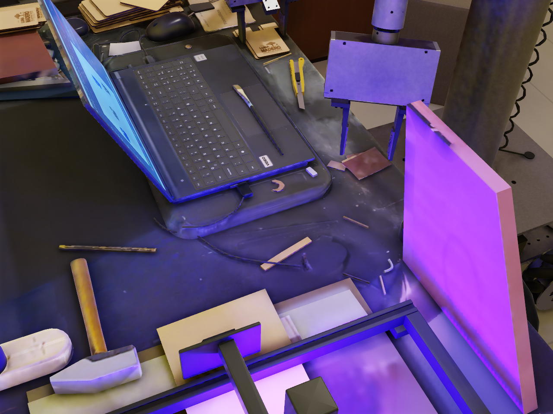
Operator: Estimate depth: the black laptop at [135, 105]. Report lengths in cm.
Robot: 115.4 centimetres.
Operator: What's the distance from my viewpoint to the reddish-brown book at [17, 62] (cm)?
Robot: 123.3 centimetres.
Operator: What depth would a depth sensor at the camera report for the hammer at [87, 373] (cm)?
Robot: 79.3 centimetres.
Operator: How big is the depth gap between the point at [224, 40] and the point at [155, 359] (cm)?
Robot: 47.6 centimetres.
Operator: Compute the norm of the vector from the rectangular framed panel at [344, 384] to the power strip at [58, 349]. Report lengths in cm.
Robot: 35.1 centimetres.
Operator: Depth reading at the black computer mouse at [170, 31] (cm)?
Robot: 133.4 centimetres.
Operator: Distance of the white paper scrap at [135, 46] relative to the black computer mouse at [170, 31] (cm)?
Robot: 8.1 centimetres.
